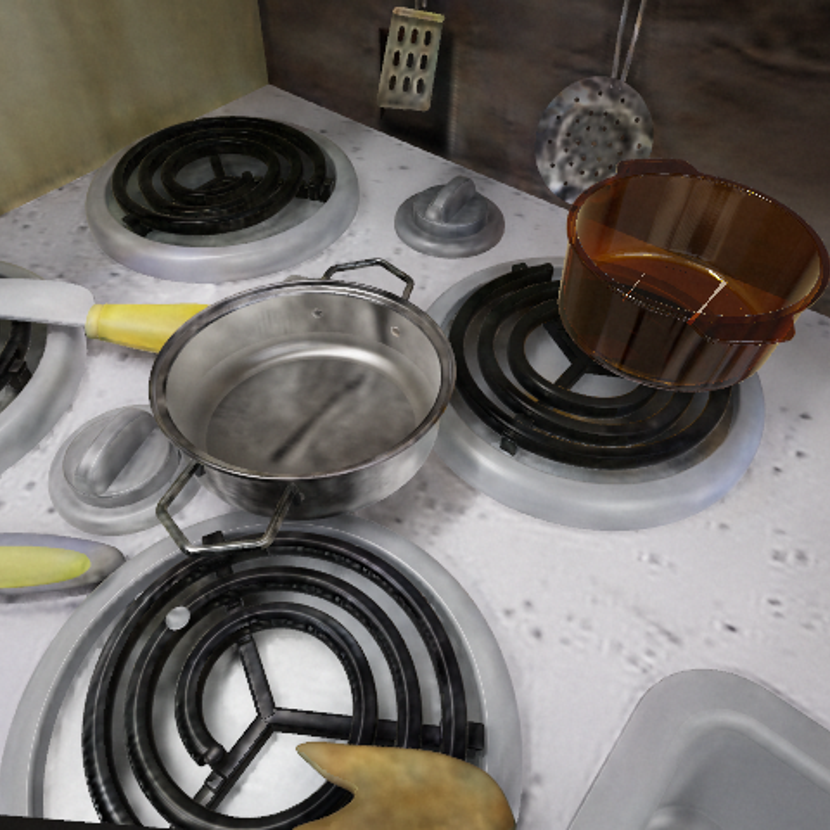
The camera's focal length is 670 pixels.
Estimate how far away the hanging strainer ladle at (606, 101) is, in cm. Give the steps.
True size ≈ 4.0 cm
Edges: (578, 81), (653, 136)
Size in the image = √((653 - 578)² + (136 - 81)²) = 93 px
Depth = focal length · true size / size in the image = 670 · 4.0 / 93 = 28.8 cm
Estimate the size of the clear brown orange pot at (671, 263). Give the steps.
True size ≈ 7.6 cm
Edges: (567, 234), (793, 325)
Size in the image = √((793 - 567)² + (325 - 234)²) = 244 px
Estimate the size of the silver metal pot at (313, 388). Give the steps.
True size ≈ 9.4 cm
Edges: (179, 449), (448, 340)
Size in the image = √((448 - 179)² + (449 - 340)²) = 290 px
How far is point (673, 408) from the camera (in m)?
0.231
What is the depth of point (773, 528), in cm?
22.3
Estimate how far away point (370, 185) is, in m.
0.353
